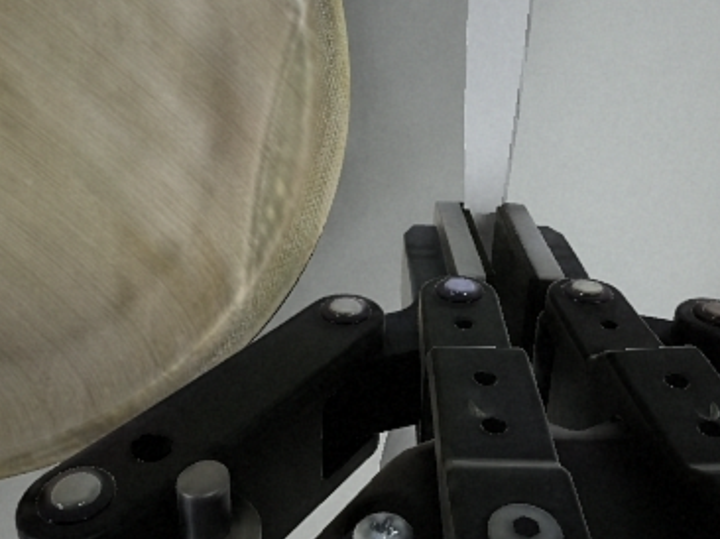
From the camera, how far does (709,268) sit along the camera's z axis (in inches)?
10.79

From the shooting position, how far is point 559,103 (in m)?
0.25

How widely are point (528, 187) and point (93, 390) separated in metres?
0.15

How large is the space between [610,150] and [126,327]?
16.6 cm

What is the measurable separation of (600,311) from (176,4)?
0.15 m

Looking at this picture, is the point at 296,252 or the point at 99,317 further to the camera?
the point at 99,317

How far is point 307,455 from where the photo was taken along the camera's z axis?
10.7 cm

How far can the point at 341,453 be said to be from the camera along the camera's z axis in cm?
11.9

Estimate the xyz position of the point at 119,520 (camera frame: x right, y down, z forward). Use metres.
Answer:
(-0.024, 0.025, 0.079)

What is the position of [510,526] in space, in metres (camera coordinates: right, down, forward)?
(0.013, 0.022, 0.067)

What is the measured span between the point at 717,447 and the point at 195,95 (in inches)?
6.98

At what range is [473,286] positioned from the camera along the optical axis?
120 millimetres

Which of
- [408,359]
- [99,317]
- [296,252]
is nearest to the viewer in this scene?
[408,359]

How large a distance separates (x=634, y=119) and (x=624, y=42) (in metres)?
0.03

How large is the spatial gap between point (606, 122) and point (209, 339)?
0.469 feet

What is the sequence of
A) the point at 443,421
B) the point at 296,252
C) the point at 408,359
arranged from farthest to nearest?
the point at 296,252
the point at 408,359
the point at 443,421

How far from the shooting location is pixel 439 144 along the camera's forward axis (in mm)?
251

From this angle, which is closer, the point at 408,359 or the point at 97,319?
the point at 408,359

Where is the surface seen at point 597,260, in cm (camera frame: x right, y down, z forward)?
(8.3, -0.3, 27.1)

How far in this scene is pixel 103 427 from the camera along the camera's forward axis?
24.3 centimetres

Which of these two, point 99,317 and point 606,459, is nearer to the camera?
point 606,459

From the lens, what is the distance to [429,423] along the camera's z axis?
108mm

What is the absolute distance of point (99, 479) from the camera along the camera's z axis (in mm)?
83
